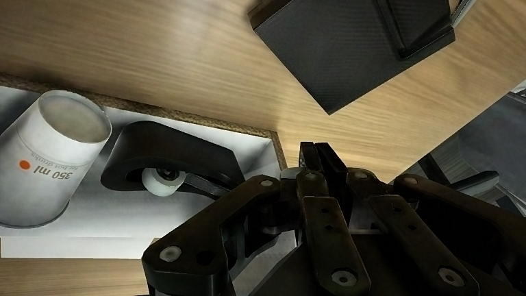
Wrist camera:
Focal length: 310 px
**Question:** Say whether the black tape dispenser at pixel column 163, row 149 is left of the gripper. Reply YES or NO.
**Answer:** YES

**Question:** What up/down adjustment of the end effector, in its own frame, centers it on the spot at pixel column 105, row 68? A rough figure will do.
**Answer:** For the arm to point straight at the spot at pixel column 105, row 68, its up/down shift in the end effector's frame is 1 inch up.

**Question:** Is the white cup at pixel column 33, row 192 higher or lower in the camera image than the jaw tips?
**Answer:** The white cup at pixel column 33, row 192 is lower in the camera image.

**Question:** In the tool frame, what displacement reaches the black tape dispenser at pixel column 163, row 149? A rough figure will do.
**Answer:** It's 5 inches to the left, 2 inches down and 5 inches forward in the gripper's frame.

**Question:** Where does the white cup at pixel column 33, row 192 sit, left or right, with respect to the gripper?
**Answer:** My answer: left.

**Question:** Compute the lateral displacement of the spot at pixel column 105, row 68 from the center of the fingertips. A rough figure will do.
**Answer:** I'd say 7 inches to the left.

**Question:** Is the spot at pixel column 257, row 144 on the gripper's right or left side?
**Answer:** Confirmed: left.

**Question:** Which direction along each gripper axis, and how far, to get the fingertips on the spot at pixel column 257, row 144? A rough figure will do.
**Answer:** The fingertips will meet the spot at pixel column 257, row 144 after a gripper-frame move of 1 inch to the left, 3 inches down and 8 inches forward.

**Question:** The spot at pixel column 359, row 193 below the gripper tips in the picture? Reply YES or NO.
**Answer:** YES.

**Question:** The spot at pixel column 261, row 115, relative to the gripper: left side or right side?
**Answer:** Left, as far as I can tell.

